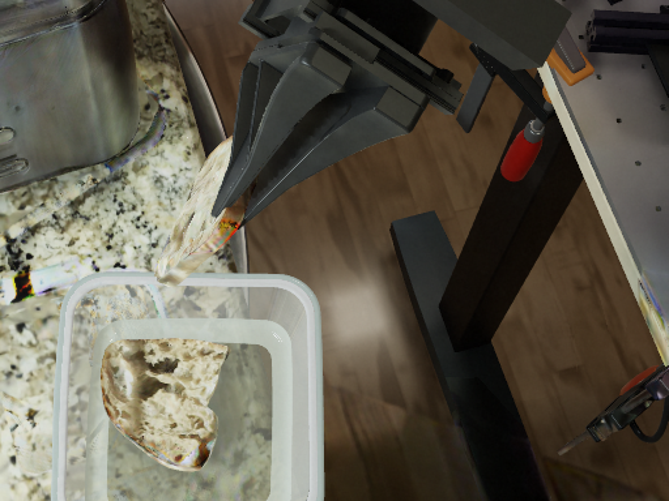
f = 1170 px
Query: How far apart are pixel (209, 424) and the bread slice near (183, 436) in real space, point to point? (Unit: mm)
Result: 18 millimetres
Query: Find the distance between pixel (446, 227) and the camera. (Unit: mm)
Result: 1861 millimetres
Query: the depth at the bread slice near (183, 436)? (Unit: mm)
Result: 750 millimetres
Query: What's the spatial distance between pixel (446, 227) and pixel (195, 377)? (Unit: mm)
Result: 1132 millimetres
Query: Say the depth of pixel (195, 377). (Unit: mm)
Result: 768 millimetres
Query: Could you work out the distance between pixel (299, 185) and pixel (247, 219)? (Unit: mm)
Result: 1306 millimetres
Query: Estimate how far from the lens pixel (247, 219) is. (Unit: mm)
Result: 563 millimetres
